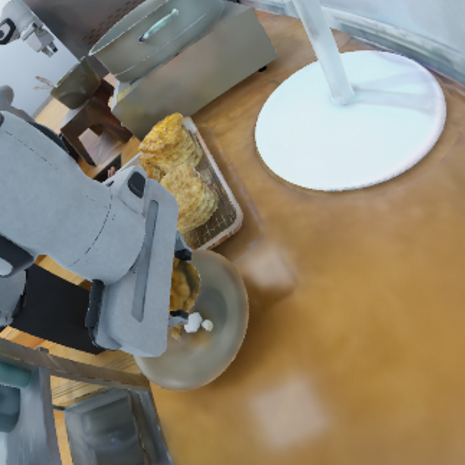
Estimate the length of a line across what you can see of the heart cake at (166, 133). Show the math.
Actual size ≈ 11.2 cm
Edges: (143, 152), (182, 121)
Apparent size = √((182 - 143)² + (152 - 121)²) = 50 px
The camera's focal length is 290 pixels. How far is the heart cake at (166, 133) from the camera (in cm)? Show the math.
Distance from the camera = focal length × actual size / apparent size = 290 × 11.2 / 50 = 65.0 cm
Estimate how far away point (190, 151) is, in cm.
62.1
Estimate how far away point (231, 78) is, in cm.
74.2
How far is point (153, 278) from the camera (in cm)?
28.6
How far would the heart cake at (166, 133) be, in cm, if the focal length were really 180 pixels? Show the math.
Distance from the camera = focal length × actual size / apparent size = 180 × 11.2 / 50 = 40.3 cm
